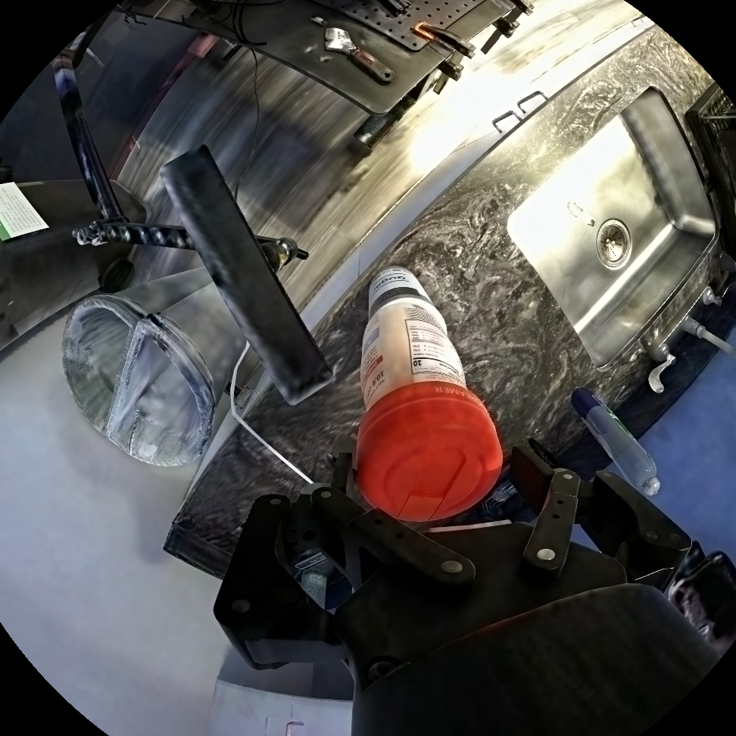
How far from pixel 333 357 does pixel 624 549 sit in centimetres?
46.4

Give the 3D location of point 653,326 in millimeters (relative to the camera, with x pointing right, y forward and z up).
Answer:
(605, 454, 91)

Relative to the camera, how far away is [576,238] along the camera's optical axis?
0.52m

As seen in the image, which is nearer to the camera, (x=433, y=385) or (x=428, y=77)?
(x=433, y=385)

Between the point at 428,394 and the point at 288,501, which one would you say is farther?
the point at 428,394

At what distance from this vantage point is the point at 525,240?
1.739ft

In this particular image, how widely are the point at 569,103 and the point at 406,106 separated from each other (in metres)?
0.79

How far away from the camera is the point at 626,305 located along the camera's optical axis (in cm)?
53.1

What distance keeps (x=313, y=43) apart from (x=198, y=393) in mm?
777

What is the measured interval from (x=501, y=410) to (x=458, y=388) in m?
0.46

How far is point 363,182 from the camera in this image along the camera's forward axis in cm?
106.8

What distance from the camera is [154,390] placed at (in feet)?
3.30

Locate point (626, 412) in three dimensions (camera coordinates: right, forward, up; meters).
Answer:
(0.586, 0.525, -0.098)

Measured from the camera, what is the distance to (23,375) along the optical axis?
0.61 m

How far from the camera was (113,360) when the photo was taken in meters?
0.90

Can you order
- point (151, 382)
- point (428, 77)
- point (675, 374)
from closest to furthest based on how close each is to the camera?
point (675, 374) → point (428, 77) → point (151, 382)

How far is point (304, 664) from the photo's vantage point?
69.1cm

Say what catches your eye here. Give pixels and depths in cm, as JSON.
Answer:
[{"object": "gooseneck faucet spout", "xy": [712, 338], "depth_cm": 34.3}, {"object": "bin", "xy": [84, 365], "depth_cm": 74.9}, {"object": "sink drain strainer", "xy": [614, 245], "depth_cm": 53.7}]
